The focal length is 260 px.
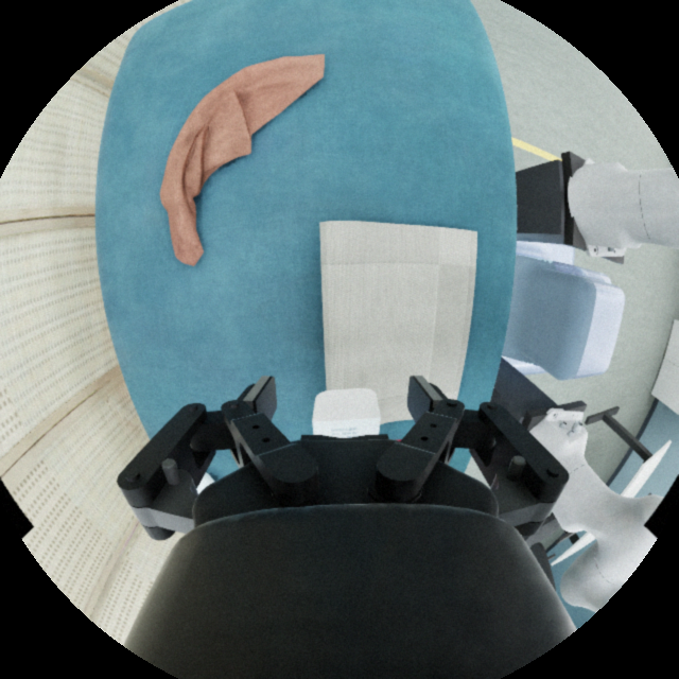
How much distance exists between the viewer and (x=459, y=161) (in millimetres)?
271

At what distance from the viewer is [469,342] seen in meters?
0.364

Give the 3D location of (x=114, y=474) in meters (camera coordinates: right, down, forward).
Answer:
(-0.726, 0.436, 0.525)

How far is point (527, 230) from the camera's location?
387 millimetres

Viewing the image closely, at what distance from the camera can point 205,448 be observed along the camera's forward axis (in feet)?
0.318

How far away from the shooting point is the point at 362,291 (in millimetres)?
306

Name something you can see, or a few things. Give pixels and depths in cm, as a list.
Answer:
- reddish-brown cloth (249, 90): 22.0 cm

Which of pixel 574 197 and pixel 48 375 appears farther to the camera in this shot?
pixel 48 375

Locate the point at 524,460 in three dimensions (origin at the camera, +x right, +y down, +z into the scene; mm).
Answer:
(58, 38, 60)

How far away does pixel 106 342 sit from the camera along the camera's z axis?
56.8 centimetres

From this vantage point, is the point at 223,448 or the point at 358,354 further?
the point at 358,354

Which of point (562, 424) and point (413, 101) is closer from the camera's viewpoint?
point (413, 101)

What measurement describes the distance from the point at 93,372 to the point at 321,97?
857 millimetres

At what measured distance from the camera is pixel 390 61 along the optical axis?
21.2 centimetres

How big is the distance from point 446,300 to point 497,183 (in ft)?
0.653

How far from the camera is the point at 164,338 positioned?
0.362 metres

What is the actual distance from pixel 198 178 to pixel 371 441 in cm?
36.2

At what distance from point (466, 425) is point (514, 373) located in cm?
66.1
